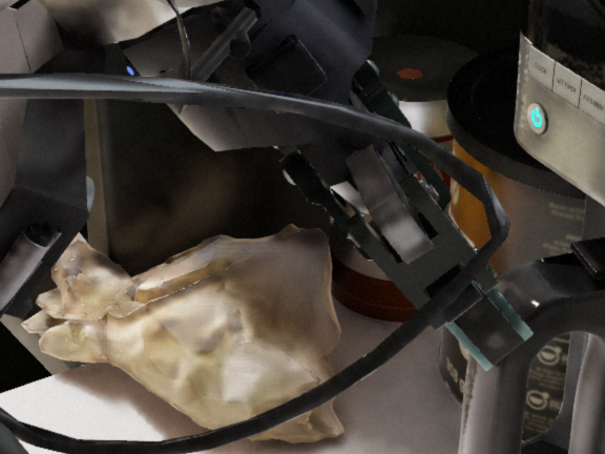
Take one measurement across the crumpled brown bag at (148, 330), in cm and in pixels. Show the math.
Physical size ≈ 15.8 cm
Opposite edges: (43, 335), (338, 323)
Size in pixels = √((338 - 43)² + (335 - 323)²) = 295 px
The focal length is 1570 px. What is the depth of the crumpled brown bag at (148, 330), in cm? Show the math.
Distance = focal length × physical size / size in pixels = 1570 × 15.8 / 295 = 84.1 cm
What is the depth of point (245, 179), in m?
0.898
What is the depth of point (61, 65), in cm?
44.5
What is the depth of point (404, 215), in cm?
45.6
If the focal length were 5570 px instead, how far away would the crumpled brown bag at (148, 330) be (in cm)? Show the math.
Distance = focal length × physical size / size in pixels = 5570 × 15.8 / 295 = 298.3 cm
